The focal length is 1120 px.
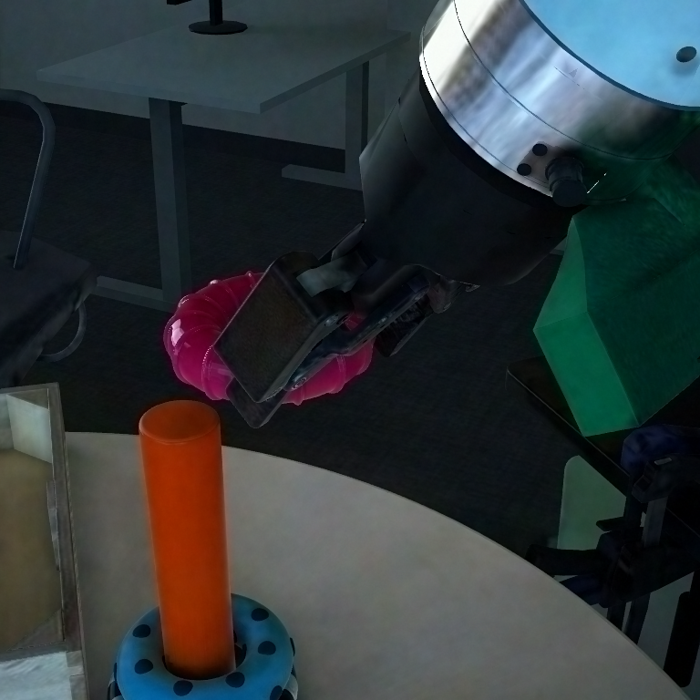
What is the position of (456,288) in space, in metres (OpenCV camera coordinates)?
(0.043, -0.025, 0.448)

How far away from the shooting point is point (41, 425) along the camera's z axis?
0.834m

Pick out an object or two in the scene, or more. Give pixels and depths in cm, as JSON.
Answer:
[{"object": "chair", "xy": [51, 272], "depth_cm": 196.8}, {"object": "ring holder", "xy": [186, 572], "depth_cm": 56.5}]

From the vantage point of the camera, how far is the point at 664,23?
0.294 meters

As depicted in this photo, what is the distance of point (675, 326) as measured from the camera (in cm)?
34.0

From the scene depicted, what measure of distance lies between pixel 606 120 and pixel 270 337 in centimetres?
13.8

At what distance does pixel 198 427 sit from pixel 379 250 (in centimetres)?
18.5

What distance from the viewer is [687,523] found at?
826 mm

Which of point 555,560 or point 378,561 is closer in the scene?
point 378,561

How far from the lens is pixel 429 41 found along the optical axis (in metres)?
0.345

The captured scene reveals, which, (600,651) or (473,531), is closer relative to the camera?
(600,651)

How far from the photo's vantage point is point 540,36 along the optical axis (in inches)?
12.10

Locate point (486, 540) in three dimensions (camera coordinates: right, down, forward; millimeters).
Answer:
(95, 132, 777)

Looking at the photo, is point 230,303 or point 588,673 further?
point 588,673

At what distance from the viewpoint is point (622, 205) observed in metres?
0.359

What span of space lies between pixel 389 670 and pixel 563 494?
42.53 inches

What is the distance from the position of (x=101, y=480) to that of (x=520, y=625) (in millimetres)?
330

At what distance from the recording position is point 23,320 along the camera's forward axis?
5.899 ft
